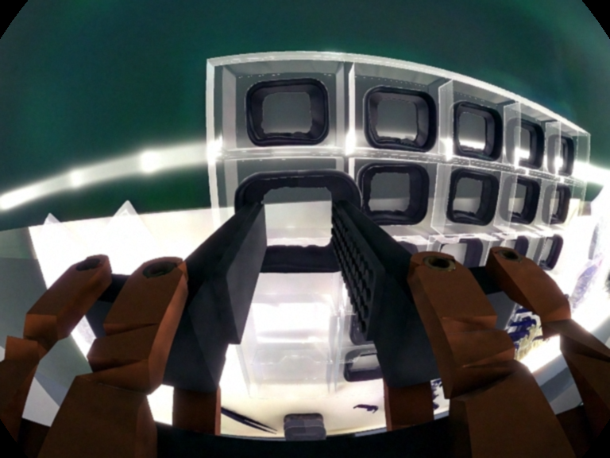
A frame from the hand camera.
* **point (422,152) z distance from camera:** 6.1 in.
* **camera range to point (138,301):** 1.1 in.
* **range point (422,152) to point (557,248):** 10.0 in.
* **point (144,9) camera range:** 4.7 in.
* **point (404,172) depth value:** 6.6 in.
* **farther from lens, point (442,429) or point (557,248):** Point (557,248).
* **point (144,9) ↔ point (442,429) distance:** 10.8 in.
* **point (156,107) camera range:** 6.0 in.
